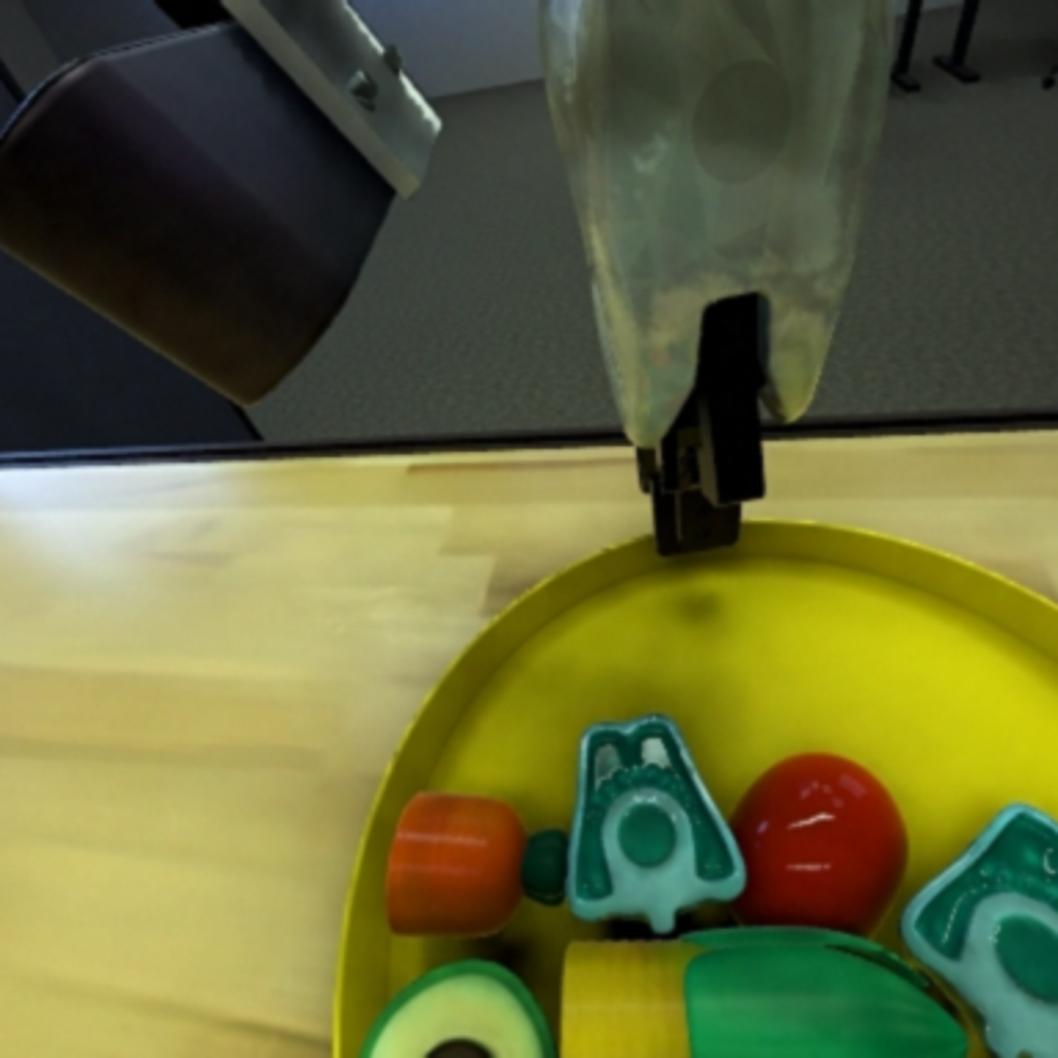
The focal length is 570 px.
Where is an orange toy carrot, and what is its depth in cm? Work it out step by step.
Location: (461, 855)
Edge pixels: (388, 865), (567, 865)
Size in pixels = 567 - 388 = 179 px
True size: about 4.7 cm
Distance = focal length * true size / size in pixels = 570 * 4.7 / 179 = 15.0 cm
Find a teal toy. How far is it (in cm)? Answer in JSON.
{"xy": [996, 927], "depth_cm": 13.4}
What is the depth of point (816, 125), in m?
0.098
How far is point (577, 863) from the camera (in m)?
0.158
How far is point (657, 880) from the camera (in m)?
0.152
